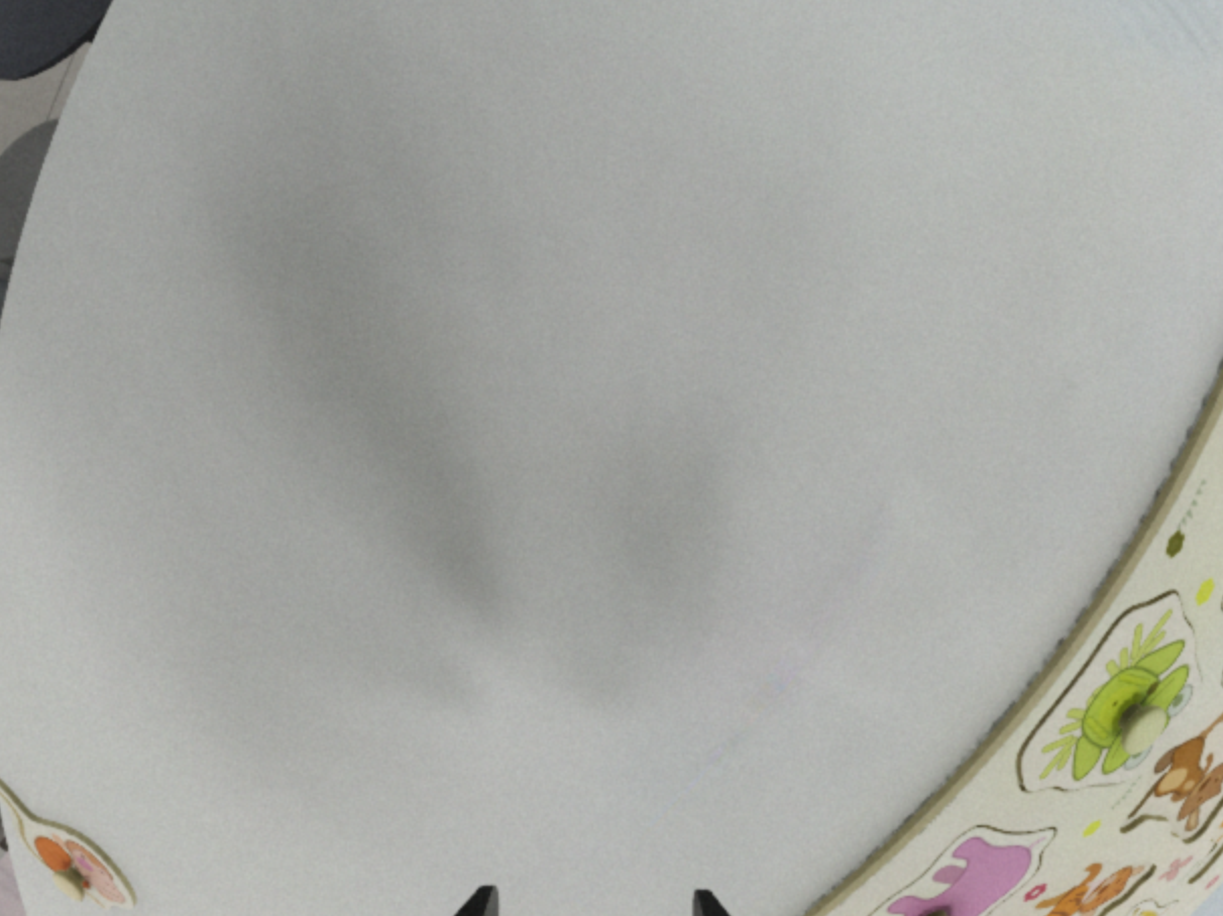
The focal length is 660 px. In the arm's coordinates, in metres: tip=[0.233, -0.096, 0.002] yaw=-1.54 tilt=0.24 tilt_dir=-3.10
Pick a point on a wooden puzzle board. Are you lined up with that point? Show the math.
Wooden puzzle board: at (1084, 866)
Spot straight below the gripper: (599, 703)
Gap right in the image ≈ 0.138 m
Gap up in the image ≈ -0.076 m
Image right, in the arm's axes = (cos(yaw), sin(yaw)) = (cos(-1.54), sin(-1.54)) = (0.031, -1.000)
Image up, in the arm's axes = (-sin(yaw), cos(yaw)) = (1.000, 0.031)
Move = gap right × image right + gap up × image up = 0.138 × (0.031, -1.000) + (-0.076) × (1.000, 0.031) = (-0.072, -0.140) m
New position = tip + move = (0.233, -0.096) + (-0.072, -0.140) = (0.161, -0.236) m
Length of the move = √((-0.072)² + (-0.140)²) = 0.157 m
Lined up (within 0.02 m)? 0.157 ≥ 0.02, so no
